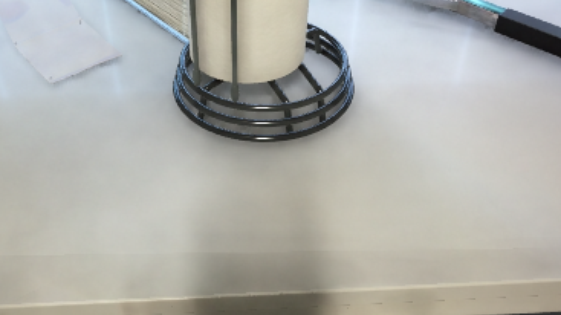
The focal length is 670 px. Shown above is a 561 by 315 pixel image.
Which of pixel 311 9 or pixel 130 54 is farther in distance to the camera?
pixel 311 9

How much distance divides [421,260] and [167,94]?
28.5cm

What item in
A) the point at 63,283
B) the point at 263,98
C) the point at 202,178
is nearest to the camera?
the point at 63,283

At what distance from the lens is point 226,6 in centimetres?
52.2

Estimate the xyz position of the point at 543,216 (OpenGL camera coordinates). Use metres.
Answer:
(0.199, -0.045, -0.517)

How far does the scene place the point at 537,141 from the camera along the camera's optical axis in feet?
1.921

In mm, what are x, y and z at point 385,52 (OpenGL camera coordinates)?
(107, 106, -688)

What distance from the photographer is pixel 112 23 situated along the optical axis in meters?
0.719

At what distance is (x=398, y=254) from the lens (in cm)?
48.3

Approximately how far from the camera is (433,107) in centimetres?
61.8

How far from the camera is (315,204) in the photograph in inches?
20.44

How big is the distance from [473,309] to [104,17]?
488 millimetres

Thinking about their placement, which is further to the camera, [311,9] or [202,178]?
[311,9]

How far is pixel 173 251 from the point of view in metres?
0.478

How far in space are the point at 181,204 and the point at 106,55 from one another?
0.743 ft

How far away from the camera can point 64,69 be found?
64.7cm

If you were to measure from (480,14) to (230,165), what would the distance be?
0.345 m
